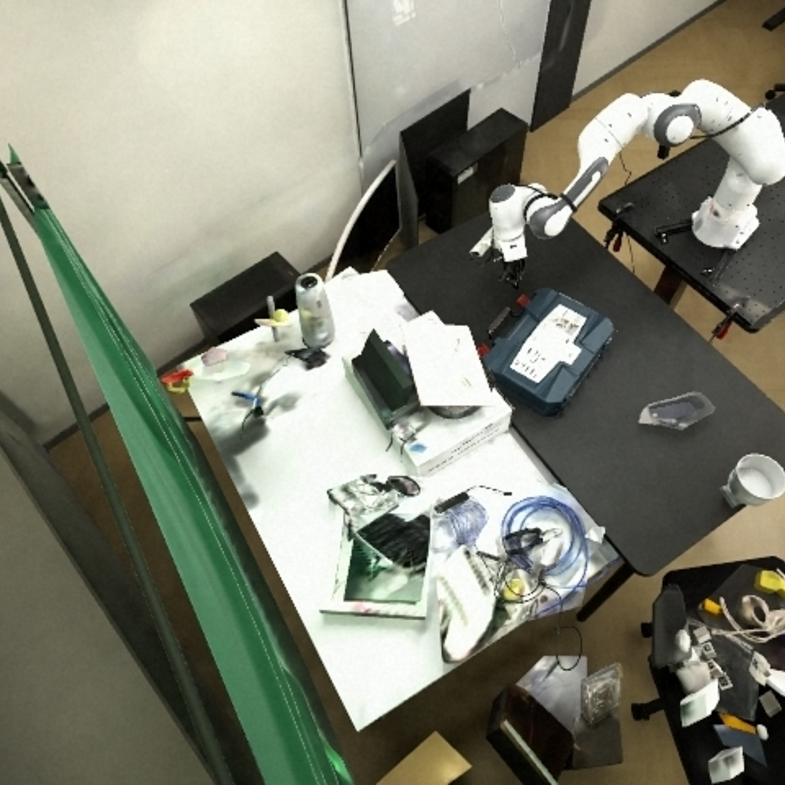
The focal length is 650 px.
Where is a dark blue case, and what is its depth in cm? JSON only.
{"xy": [535, 355], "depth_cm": 191.9}
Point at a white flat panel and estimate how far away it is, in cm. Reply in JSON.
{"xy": [432, 345], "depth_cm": 183.0}
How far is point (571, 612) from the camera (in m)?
2.336
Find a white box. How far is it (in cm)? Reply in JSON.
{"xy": [448, 437], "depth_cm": 178.4}
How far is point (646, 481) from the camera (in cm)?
180.4
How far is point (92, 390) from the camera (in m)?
2.659
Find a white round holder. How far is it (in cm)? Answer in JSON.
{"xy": [753, 473], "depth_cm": 172.6}
